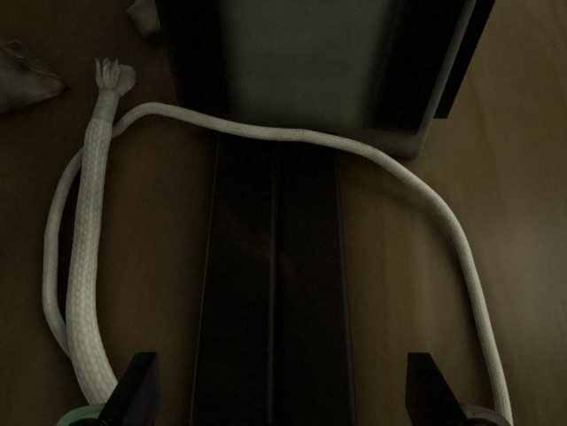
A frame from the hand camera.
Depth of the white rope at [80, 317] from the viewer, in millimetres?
208 millimeters.
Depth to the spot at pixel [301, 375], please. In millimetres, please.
197 millimeters.
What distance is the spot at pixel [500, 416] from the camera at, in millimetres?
136 millimeters.
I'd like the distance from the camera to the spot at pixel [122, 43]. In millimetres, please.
327 millimeters.
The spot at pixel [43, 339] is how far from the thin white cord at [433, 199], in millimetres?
199 millimeters.
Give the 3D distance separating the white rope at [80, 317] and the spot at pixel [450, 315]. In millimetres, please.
166 millimeters.
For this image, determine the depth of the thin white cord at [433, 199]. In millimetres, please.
248 millimeters.
